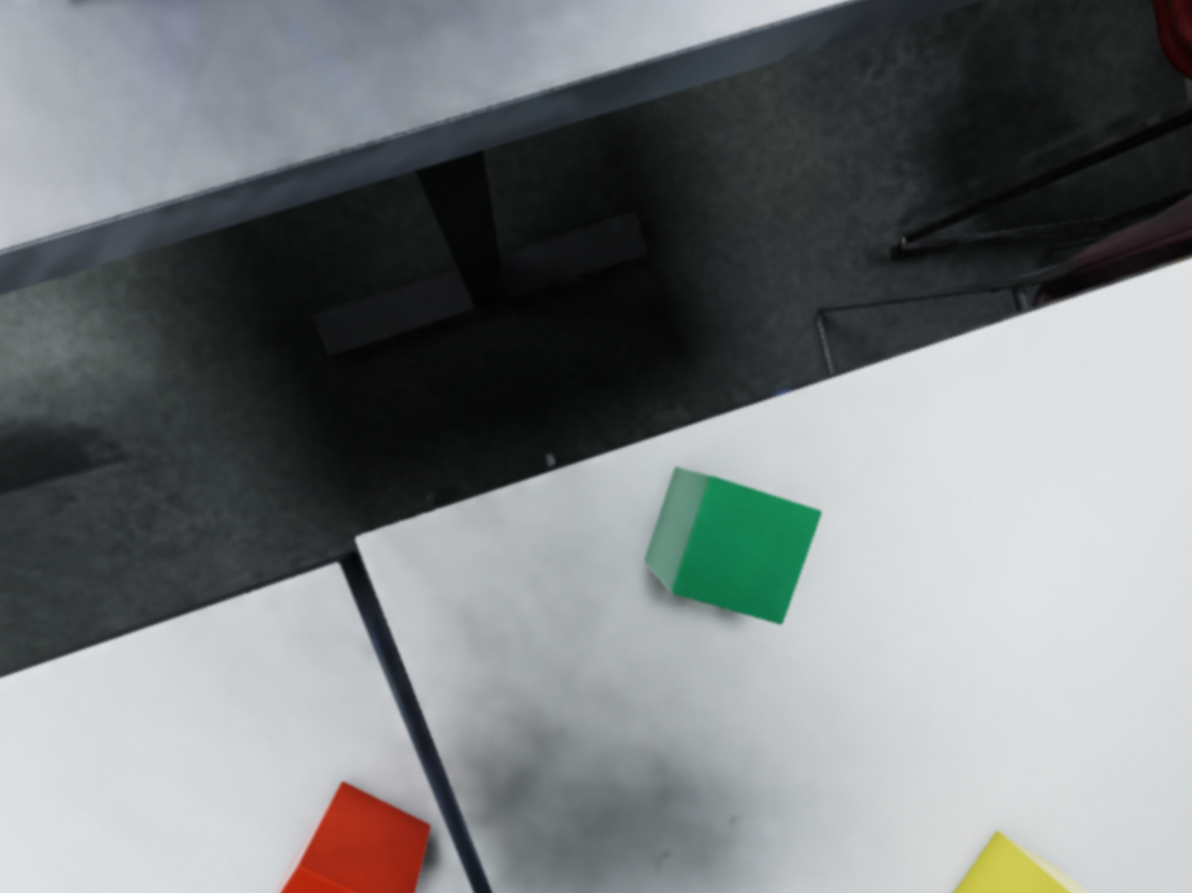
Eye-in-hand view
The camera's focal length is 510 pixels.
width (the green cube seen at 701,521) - 6.6 centimeters
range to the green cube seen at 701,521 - 20.0 centimeters
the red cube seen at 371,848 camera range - 22.3 centimeters
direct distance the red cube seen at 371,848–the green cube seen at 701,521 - 20.2 centimeters
